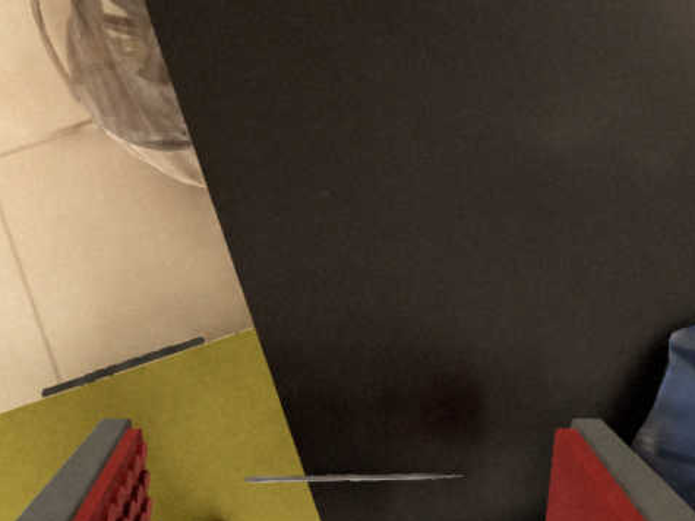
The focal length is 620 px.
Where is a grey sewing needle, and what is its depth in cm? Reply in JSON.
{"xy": [334, 477], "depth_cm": 12.6}
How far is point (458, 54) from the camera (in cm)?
12.7
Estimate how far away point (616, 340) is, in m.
0.129
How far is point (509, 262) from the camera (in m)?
0.128
